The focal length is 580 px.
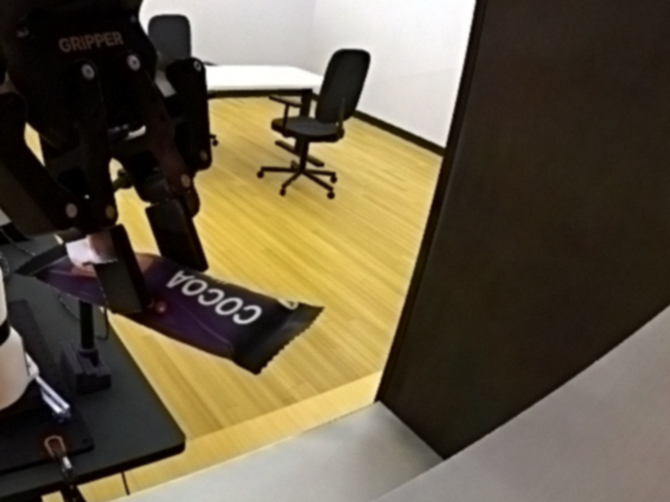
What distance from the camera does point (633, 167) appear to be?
630mm

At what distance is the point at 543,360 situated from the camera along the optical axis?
0.767m

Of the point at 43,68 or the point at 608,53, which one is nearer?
the point at 43,68

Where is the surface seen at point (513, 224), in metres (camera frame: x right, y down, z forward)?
(0.247, -0.038, 0.778)

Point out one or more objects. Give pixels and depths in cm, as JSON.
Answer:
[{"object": "purple snack bar", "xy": [237, 337], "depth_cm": 21.6}]

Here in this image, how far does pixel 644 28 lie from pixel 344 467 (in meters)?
0.752

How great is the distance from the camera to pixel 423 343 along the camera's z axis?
0.942m

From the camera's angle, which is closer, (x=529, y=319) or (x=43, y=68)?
(x=43, y=68)

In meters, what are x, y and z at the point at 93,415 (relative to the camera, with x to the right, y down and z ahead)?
(-0.398, 0.276, 0.881)

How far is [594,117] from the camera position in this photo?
0.658 m

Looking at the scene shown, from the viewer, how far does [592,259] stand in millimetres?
692

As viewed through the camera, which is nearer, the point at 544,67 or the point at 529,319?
the point at 544,67

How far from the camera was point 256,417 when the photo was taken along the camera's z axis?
213.2 cm

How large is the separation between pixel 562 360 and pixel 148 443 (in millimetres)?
638

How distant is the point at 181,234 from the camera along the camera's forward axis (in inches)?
10.04

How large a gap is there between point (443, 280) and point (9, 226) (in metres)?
1.055

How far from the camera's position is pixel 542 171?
28.75 inches

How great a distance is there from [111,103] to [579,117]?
611 millimetres
